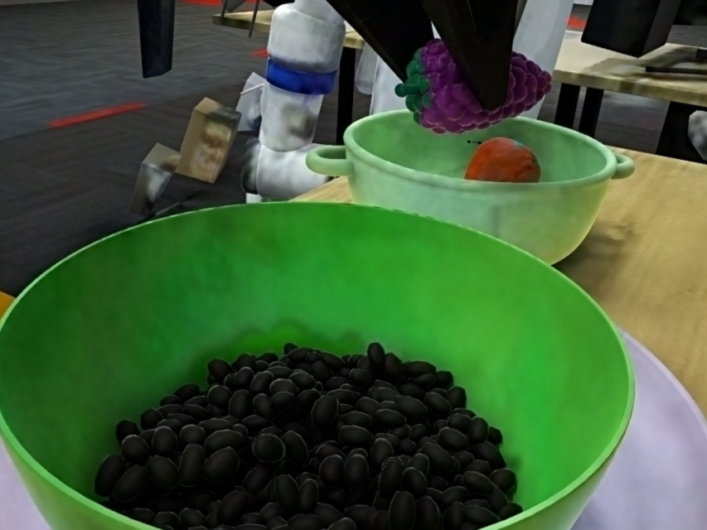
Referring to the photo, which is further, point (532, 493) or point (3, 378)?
point (532, 493)

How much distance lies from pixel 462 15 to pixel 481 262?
0.339 ft

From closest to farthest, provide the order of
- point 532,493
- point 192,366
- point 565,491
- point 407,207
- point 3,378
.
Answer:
point 565,491
point 3,378
point 532,493
point 192,366
point 407,207

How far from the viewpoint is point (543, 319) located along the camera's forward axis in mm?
212

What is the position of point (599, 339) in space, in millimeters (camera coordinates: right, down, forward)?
(66, 20, 185)

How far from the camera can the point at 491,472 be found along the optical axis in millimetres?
203

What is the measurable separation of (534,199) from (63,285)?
225 mm

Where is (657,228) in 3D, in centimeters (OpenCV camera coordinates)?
(19.6, -2.3, 44.4)

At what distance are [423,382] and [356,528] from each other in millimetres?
62

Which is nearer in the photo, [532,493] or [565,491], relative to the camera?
[565,491]

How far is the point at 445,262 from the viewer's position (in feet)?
0.79

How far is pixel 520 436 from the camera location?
20.9 centimetres

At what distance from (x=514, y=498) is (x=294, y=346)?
3.71 inches

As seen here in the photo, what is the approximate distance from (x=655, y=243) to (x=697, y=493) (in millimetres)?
244

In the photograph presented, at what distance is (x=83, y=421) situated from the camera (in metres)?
0.20

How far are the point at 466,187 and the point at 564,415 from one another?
15.9 cm

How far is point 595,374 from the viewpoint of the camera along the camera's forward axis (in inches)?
7.22

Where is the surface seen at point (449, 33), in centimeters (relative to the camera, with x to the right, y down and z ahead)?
(3.8, -9.2, 27.4)

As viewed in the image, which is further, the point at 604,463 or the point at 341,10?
the point at 341,10

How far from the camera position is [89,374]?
203 mm

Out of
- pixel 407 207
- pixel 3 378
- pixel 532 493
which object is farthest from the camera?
pixel 407 207

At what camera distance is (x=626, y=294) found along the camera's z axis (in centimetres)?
35.8

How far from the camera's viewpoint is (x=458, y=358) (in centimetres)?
23.8
